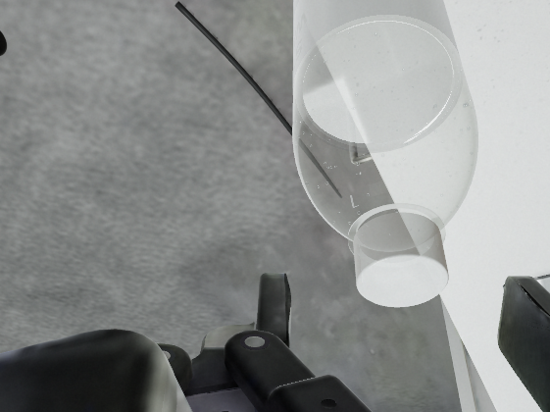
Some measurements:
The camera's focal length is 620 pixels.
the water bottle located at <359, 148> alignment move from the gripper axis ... left by 0 cm, up by 3 cm
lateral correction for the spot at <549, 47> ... right
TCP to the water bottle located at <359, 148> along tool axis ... 5 cm
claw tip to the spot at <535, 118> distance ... 41 cm
